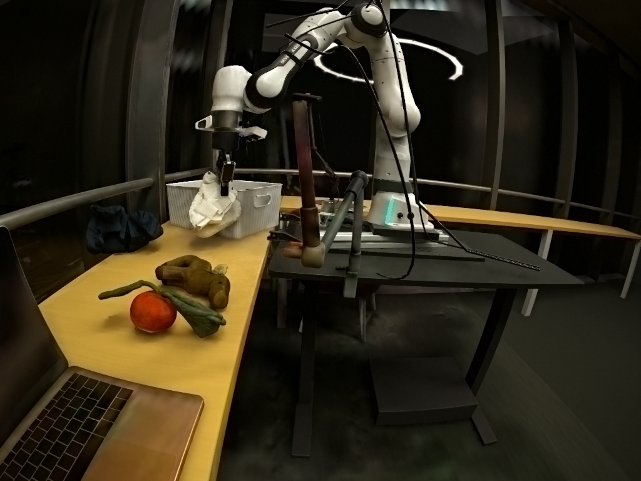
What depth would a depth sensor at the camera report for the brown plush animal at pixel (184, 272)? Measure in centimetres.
53.8

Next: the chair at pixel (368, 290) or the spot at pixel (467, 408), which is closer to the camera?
spot at pixel (467, 408)

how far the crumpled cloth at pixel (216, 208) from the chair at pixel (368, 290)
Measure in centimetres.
102.6

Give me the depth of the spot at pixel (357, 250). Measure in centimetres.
63.6

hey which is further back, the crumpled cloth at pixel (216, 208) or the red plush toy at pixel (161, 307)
crumpled cloth

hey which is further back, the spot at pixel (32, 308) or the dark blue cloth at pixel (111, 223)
dark blue cloth at pixel (111, 223)

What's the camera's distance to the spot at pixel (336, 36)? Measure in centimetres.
74.2

